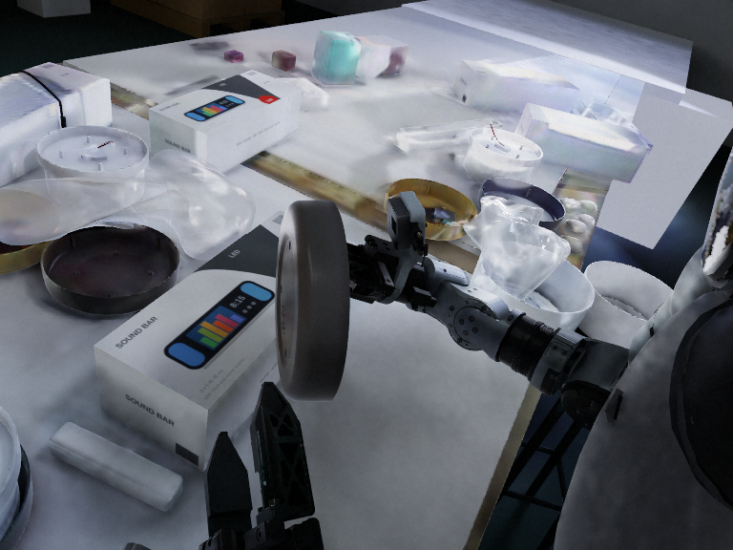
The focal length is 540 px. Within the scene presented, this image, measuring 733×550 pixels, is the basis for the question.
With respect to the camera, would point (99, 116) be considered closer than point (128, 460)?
No

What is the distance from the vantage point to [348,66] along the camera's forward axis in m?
1.535

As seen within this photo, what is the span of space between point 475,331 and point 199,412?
11.17 inches

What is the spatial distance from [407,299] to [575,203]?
2.654ft

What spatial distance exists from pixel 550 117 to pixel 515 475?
0.870 meters

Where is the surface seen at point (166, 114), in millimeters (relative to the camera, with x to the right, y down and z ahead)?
(-363, -292, 958)

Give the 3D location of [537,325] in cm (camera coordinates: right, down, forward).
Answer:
(17.0, 5.0, 55.1)

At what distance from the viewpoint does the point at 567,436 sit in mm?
1300

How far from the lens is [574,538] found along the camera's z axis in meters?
0.252

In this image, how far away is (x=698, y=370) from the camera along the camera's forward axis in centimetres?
24.5

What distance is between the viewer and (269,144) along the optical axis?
3.732ft

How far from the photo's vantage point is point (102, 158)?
85.3 centimetres

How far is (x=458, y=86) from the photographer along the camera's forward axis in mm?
1726

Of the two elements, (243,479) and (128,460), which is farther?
(128,460)

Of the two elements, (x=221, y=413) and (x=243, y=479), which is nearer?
(x=243, y=479)

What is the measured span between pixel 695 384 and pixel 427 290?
347 millimetres

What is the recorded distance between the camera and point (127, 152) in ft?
2.910
